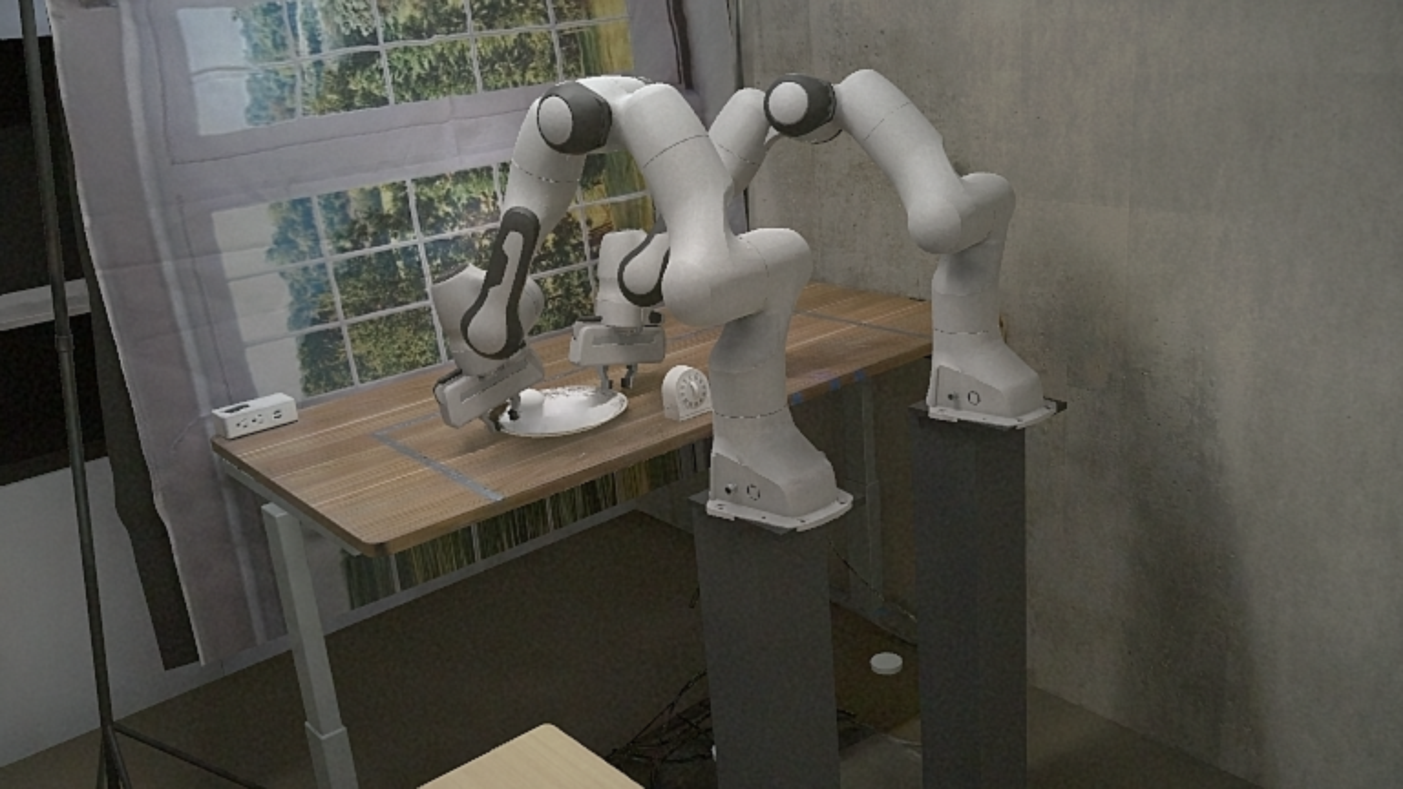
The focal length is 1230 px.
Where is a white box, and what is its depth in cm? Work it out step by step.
Pixel: (271, 411)
Opposite edges: (215, 427), (295, 405)
Size in the image = sqrt((295 - 215)**2 + (427 - 405)**2) = 83 px
Actual size ~ 14.9 cm
Distance = focal length * actual size / size in the image = 1230 * 14.9 / 83 = 220.8 cm
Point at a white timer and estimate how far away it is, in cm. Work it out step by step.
Pixel: (687, 382)
Opposite edges: (682, 365), (689, 417)
Size in the image = sqrt((689 - 682)**2 + (417 - 365)**2) = 52 px
Actual size ~ 9.4 cm
Distance = focal length * actual size / size in the image = 1230 * 9.4 / 52 = 222.3 cm
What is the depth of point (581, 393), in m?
2.35
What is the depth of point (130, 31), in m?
2.20
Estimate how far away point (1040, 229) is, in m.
2.53
